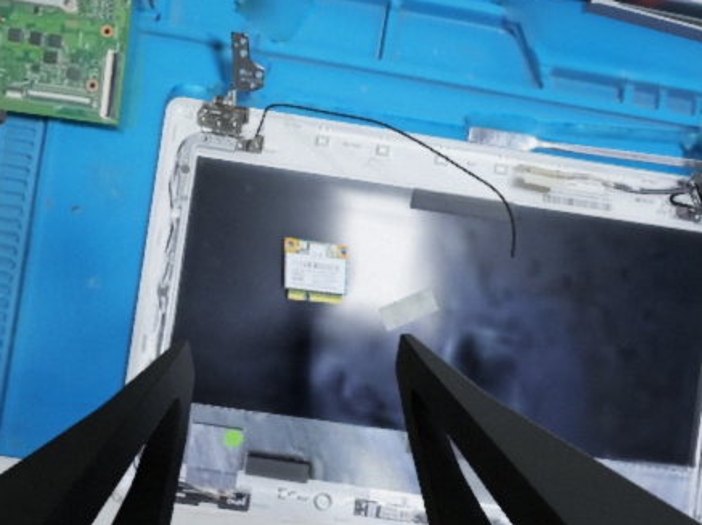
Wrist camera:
Not the length, the width: how wide is the wifi card at (x=310, y=276), in cm? 3.1
Depth estimate for the long thin strip at (x=624, y=10), please. Report lengths in cm. 19.2
I'm wondering how far the green motherboard at (x=16, y=18) is from the long thin strip at (x=624, y=10). Report lengths in cm. 28.4
